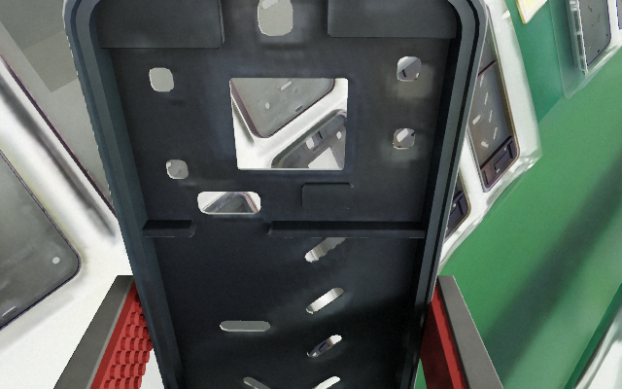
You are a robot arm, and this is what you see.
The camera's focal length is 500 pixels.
> How much distance separates the camera from the point at (225, 313), in m?
0.138
> What's the as-the-crow-flies distance from the point at (122, 159) to the point at (213, 108), in m?
0.022
> how far the point at (11, 366) from the point at (117, 388)
Answer in m.
0.167
> Of the point at (11, 366) and the point at (213, 108), which sits deeper in the scene?
point at (11, 366)
> i need the depth for the point at (330, 217)
Answer in m.
0.119
> what depth is the point at (122, 159) at
Answer in m.
0.105
